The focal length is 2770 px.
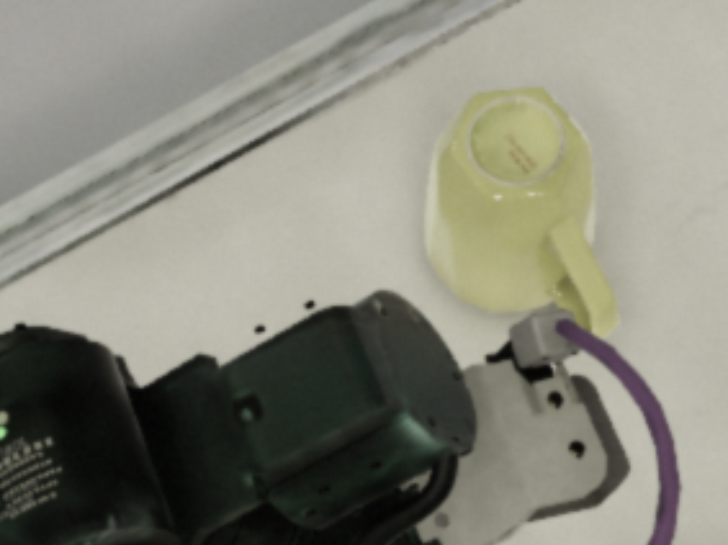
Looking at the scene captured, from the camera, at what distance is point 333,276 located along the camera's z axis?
1.385 meters

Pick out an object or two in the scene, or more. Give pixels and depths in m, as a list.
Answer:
- light green mug (505, 248): 1.303 m

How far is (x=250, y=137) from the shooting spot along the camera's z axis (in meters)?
1.434

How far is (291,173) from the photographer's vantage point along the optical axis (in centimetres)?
140.7

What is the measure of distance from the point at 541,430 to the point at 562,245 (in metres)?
0.372

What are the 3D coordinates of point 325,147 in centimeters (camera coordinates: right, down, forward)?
(-2.0, -6.4, 141.2)

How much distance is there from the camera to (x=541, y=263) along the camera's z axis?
1.322m

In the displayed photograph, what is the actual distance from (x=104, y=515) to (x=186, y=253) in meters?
0.594

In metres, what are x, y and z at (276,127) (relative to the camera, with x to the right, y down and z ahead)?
(-0.045, -0.075, 1.438)

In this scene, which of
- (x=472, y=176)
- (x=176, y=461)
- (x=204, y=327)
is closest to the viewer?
(x=176, y=461)

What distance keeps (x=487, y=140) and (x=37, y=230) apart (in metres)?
0.288

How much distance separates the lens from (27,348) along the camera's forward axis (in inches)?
32.41

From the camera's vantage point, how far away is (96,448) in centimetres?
81.3

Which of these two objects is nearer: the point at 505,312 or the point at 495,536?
the point at 495,536

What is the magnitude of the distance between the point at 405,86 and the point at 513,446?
0.520 metres

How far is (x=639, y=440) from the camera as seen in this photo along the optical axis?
135.0cm

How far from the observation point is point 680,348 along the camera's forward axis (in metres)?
1.368

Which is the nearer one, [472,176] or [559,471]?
[559,471]
